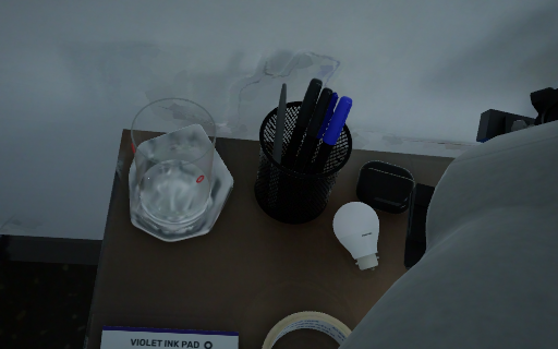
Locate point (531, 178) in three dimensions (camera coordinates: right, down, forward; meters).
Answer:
(0.099, 0.002, 0.246)

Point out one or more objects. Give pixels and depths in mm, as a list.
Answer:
- black mesh pen holder [311, 214]: 634 mm
- white light bulb [362, 230]: 602 mm
- tape roll [301, 321]: 564 mm
- clear container [179, 187]: 543 mm

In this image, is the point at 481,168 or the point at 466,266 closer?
the point at 466,266

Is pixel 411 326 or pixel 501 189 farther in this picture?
pixel 501 189

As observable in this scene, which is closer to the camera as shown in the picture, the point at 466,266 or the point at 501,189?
the point at 466,266

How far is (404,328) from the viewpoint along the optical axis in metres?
0.168

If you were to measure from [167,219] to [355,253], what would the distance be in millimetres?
184

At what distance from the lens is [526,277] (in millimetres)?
180

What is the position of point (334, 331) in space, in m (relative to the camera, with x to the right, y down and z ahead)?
(0.050, 0.142, 0.569)

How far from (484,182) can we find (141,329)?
374mm

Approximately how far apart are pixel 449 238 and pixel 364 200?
0.422m

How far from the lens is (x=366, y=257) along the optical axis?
0.608 metres

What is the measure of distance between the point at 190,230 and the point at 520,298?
0.460 m

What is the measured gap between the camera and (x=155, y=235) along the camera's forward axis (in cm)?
60.6

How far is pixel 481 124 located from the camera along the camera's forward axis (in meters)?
0.520

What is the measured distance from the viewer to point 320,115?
0.591 m

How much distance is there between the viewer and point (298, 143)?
61.6 cm

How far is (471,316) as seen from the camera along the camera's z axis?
0.165 m
